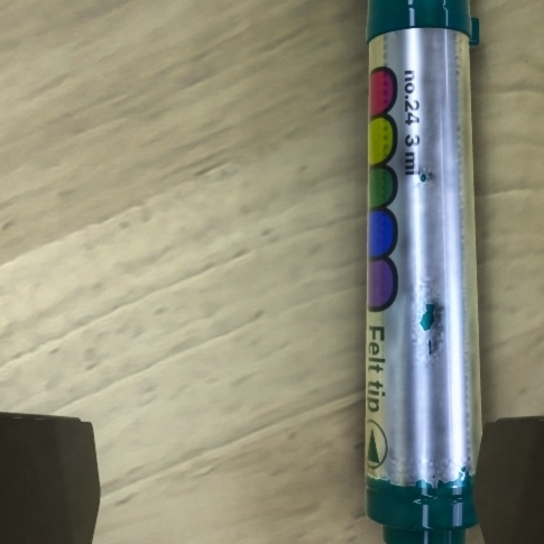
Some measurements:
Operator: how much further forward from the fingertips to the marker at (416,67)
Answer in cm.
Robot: roughly 6.6 centimetres
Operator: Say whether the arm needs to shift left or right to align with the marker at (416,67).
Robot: right
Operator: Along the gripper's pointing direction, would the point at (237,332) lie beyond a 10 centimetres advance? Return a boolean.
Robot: false
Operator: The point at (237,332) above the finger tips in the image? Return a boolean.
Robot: true
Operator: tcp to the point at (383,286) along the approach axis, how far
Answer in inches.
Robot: roughly 1.9 inches
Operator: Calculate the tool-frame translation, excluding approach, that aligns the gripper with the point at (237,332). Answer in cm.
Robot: left 0.7 centimetres, then down 2.6 centimetres
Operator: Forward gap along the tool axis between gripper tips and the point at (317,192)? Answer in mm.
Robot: roughly 73 millimetres
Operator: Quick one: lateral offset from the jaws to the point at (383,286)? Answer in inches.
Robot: right 0.7 inches
